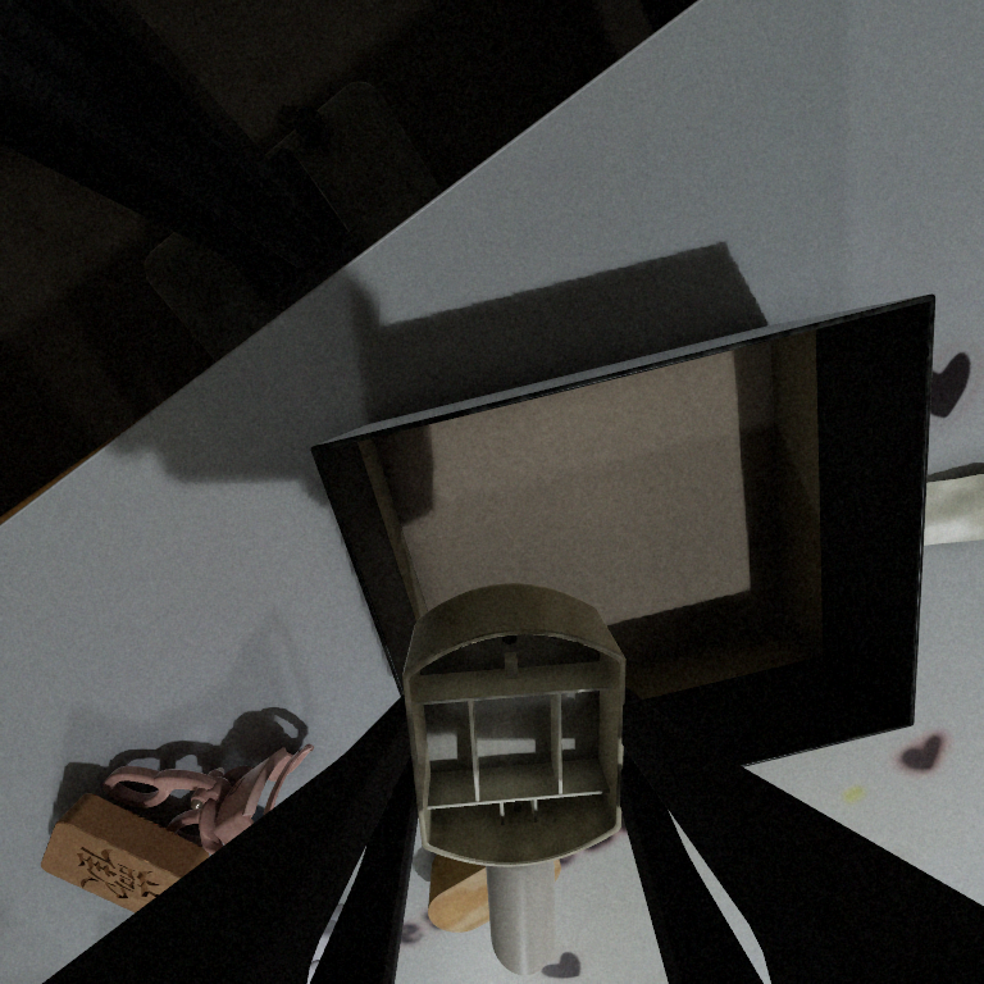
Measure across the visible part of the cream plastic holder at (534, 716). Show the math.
Actual size ~ 4.6 cm
Edge pixels: (414, 776), (620, 781)
Size in pixels = sqrt((620 - 414)**2 + (781 - 776)**2) = 206 px
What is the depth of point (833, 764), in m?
0.26
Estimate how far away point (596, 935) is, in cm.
29.0
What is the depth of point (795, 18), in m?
0.16
